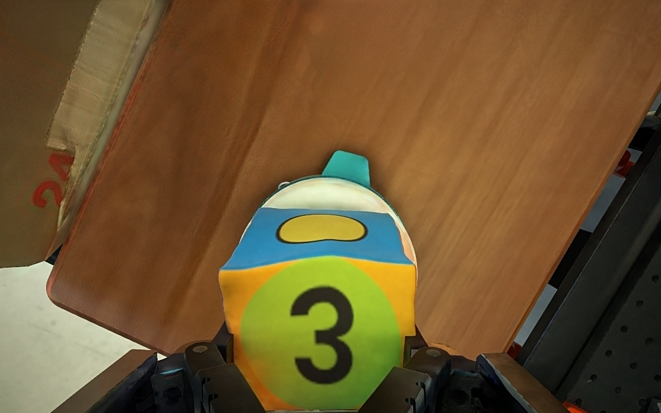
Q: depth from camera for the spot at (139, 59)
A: 0.331 m
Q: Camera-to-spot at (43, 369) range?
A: 1.125 m
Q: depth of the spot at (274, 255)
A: 0.166 m
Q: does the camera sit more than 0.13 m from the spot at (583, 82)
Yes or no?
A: yes
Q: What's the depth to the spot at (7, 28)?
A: 0.230 m
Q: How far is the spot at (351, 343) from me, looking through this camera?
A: 0.156 m
